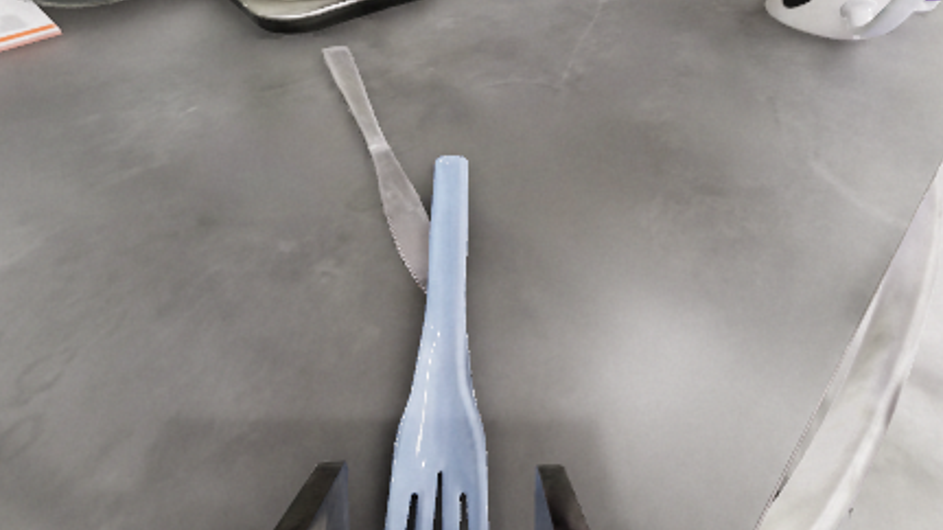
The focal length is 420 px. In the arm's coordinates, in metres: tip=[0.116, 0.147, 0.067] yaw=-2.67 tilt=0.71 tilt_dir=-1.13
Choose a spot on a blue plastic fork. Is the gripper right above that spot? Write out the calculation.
Blue plastic fork: at (432, 415)
Going straight down, the gripper lands at: (444, 509)
Error right in the image ≈ -0.005 m
Error up in the image ≈ 0.025 m
Image right, in the arm's axes = (cos(yaw), sin(yaw)) = (cos(-2.67), sin(-2.67)) = (-0.891, -0.454)
Image up, in the arm's axes = (-sin(yaw), cos(yaw)) = (0.454, -0.891)
Move = error right × image right + error up × image up = -0.005 × (-0.891, -0.454) + 0.025 × (0.454, -0.891) = (0.016, -0.020) m
Goal = tip + move = (0.116, 0.147) + (0.016, -0.020) = (0.132, 0.127) m
Length of the move = √(0.016² + (-0.020)²) = 0.026 m
Lined up (within 0.02 m)? 0.026 ≥ 0.02, so no
